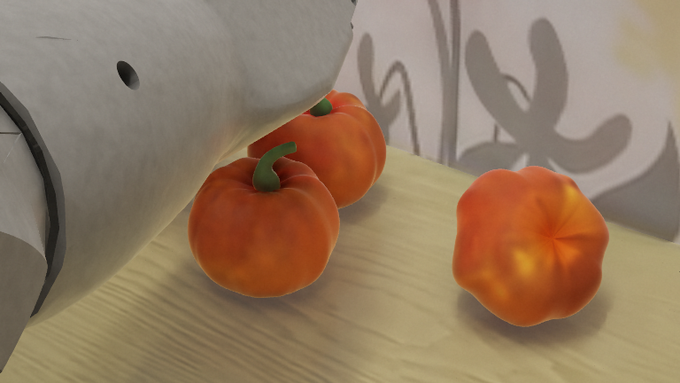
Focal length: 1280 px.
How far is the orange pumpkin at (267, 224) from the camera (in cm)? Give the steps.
Real size ≈ 8.1 cm
Edges: (194, 258), (331, 195)
Apparent size = √((331 − 194)² + (258 − 195)²) = 151 px
Depth = focal length × real size / apparent size = 1280 × 8.1 / 151 = 68.7 cm
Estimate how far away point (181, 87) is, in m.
0.429
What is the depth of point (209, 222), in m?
0.676
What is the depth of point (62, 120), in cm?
36.3
